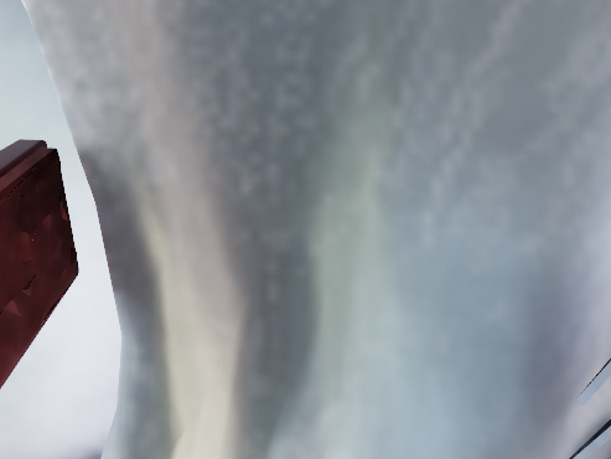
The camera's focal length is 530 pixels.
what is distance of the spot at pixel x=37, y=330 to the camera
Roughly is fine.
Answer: about 7 cm
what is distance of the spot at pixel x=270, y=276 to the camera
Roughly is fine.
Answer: about 4 cm
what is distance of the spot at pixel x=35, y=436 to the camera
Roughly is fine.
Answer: about 24 cm
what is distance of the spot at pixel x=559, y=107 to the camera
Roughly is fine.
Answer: about 4 cm
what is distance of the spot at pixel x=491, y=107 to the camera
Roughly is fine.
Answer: about 4 cm
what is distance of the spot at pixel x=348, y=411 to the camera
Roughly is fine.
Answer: about 4 cm
